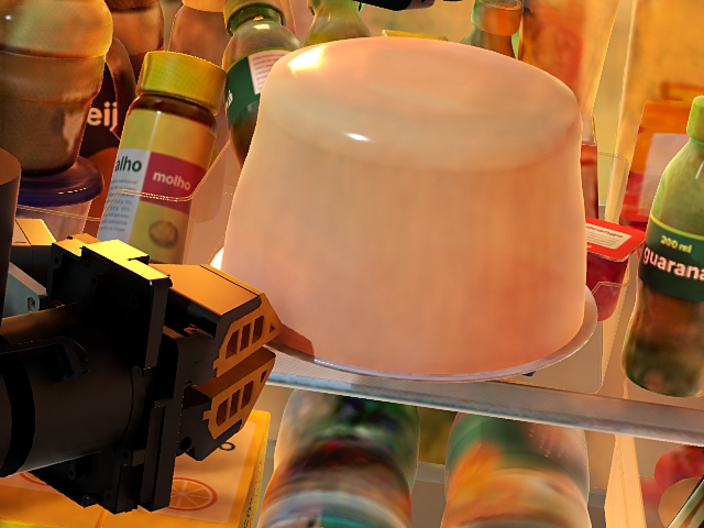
quick q: the plate at (592,315) under 130 centimeters from the cam? Write 1 for yes and 0 for no.
=> 1
Tell me if the spot at pixel (79,140) is farther away than the peach-pink rounded container at (470,213). Write 1 for yes and 0 for no.
=> 1
need distance the spot at pixel (79,140) to the spot at pixel (551,188)
Give it in centimeters.
=> Roughly 31.8 centimeters.
Compared with the spot at pixel (250,166), is the spot at pixel (358,492) closer to the camera? Write 1 for yes and 0 for no.
=> 0
What is the distance between the camera and the spot at pixel (551,188), in centimeters?
=> Roughly 84.5 centimeters.
